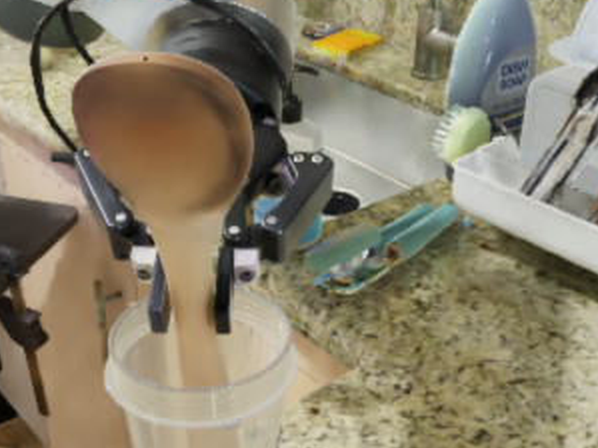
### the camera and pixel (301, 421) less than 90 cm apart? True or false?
true

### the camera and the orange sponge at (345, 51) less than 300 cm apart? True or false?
true

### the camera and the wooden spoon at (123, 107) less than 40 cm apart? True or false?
true

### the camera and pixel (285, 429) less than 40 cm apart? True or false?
false

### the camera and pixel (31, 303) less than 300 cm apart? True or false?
true

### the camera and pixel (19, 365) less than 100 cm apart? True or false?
false

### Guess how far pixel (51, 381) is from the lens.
Its depth is about 153.3 cm.

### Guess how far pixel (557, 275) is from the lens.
82.9 cm.

